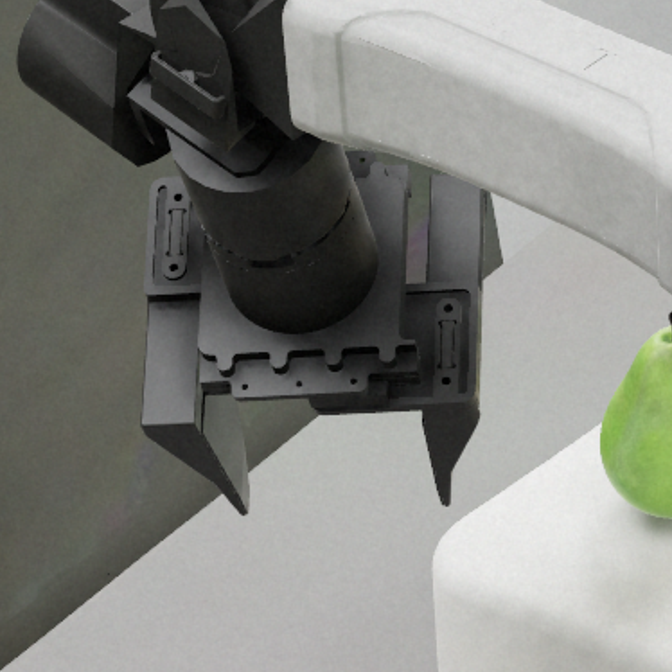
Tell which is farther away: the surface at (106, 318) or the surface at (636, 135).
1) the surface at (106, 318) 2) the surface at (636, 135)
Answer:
1)
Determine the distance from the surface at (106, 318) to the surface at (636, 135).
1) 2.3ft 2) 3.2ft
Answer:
2)
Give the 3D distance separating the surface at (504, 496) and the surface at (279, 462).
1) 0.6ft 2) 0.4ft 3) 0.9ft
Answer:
3)
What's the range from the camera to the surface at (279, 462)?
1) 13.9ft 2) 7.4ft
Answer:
2)
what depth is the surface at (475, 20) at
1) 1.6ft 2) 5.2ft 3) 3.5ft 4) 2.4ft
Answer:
2)
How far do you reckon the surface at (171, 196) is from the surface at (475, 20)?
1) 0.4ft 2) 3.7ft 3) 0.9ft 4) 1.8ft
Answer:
3)
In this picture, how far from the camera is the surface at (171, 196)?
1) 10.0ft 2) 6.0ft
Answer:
2)
